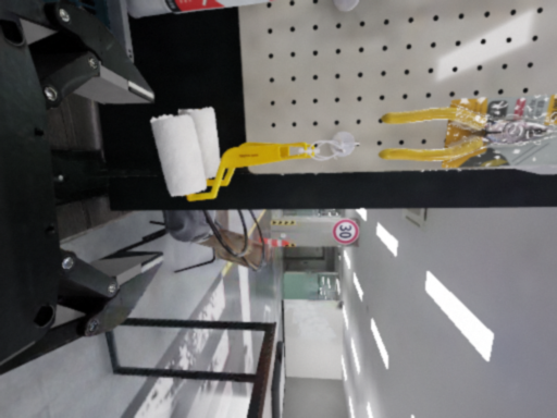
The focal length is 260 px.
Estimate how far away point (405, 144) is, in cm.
35.6
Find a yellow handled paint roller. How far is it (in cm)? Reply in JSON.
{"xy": [185, 167], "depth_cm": 27.2}
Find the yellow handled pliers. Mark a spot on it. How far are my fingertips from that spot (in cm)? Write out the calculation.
Where the fingertips would meet: at (146, 180), depth ≈ 15.7 cm
Yellow handled pliers: at (468, 136), depth ≈ 27.1 cm
Forward = object depth − fingertip depth = 27.1 − 15.7 = 11.4 cm
Right of the fingertips ≈ 27.6 cm
Down from the fingertips ≈ -5.8 cm
Total distance = √(forward² + right² + down²) = √(11.4² + 27.6² + (-5.8)²) = 30.4 cm
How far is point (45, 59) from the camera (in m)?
0.10
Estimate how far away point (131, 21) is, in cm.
40.8
